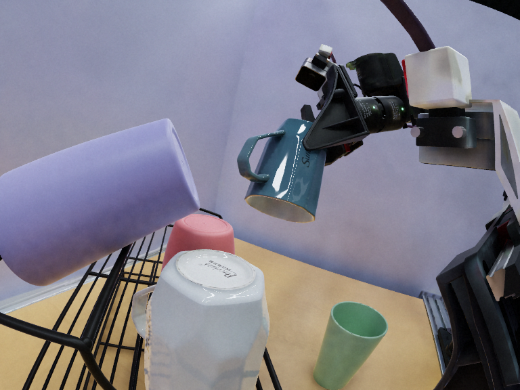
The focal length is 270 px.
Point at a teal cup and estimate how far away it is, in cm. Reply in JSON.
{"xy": [284, 158], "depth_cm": 28.6}
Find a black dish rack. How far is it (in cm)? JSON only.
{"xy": [104, 299], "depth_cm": 10.8}
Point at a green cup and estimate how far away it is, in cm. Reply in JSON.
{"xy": [351, 344], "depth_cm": 29.5}
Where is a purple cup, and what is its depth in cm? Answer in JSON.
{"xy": [53, 229], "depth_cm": 11.6}
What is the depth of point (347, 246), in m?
0.775
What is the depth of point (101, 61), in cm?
39.9
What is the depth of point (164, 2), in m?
0.468
